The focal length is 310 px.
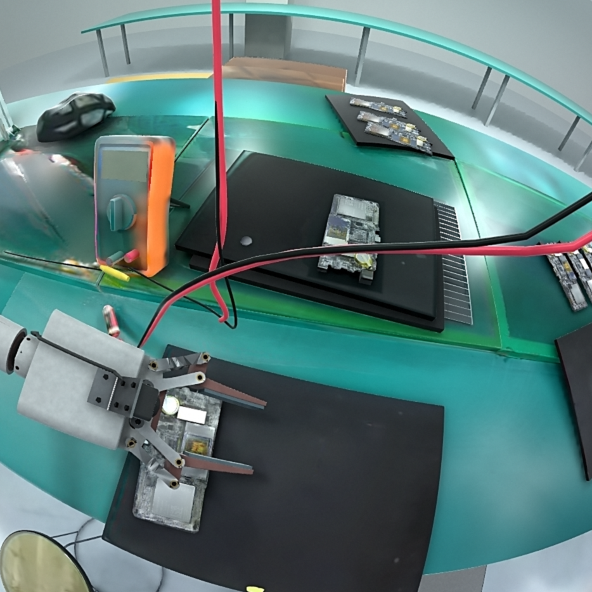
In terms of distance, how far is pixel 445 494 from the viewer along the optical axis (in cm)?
28.8

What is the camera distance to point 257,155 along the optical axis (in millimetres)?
511

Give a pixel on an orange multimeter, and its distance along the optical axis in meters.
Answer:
(125, 219), 0.321 meters

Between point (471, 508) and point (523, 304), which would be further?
point (523, 304)

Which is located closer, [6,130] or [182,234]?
[182,234]

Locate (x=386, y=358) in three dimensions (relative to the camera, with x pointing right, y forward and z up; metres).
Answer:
(0.114, 0.377, -0.078)

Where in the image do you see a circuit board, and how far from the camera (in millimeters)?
[403, 140], 603 millimeters

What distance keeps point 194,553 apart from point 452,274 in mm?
488

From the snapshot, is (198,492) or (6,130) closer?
(198,492)

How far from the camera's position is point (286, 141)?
1.913 ft

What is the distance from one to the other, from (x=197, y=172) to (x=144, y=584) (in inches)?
47.82

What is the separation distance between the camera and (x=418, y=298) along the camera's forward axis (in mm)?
378

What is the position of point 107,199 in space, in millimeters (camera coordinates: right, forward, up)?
(-226, 318, 115)

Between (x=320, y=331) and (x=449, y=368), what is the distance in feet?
0.596

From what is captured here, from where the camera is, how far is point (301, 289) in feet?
1.254

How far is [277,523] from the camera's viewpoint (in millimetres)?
256

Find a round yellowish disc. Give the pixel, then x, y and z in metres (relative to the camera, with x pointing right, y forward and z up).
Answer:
[51,560], at (-0.525, 0.354, -0.582)

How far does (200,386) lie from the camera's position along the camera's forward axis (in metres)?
0.246

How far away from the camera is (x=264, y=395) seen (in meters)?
0.329

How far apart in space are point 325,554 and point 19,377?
1.432ft

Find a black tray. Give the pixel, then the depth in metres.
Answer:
(357,136), 0.599 metres
